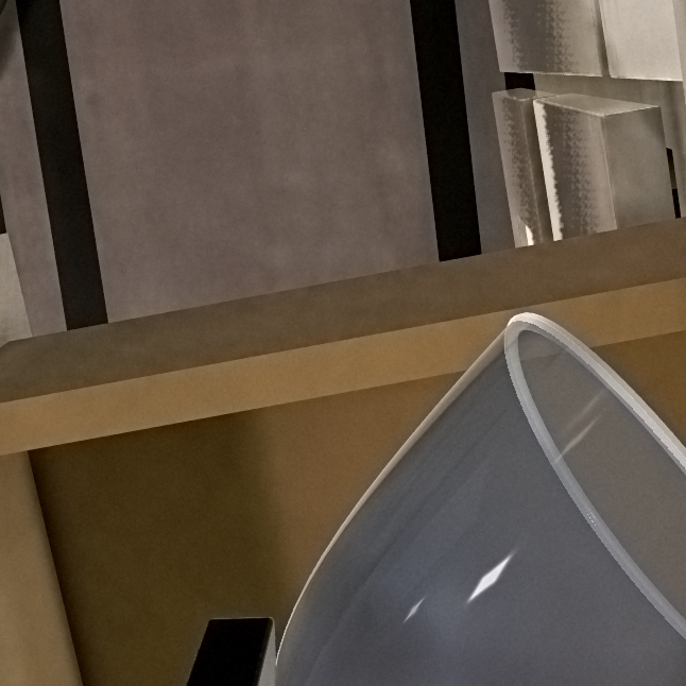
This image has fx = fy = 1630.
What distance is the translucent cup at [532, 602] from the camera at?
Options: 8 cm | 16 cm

16 cm

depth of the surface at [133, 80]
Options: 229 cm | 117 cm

117 cm

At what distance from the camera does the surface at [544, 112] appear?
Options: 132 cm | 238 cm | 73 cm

73 cm

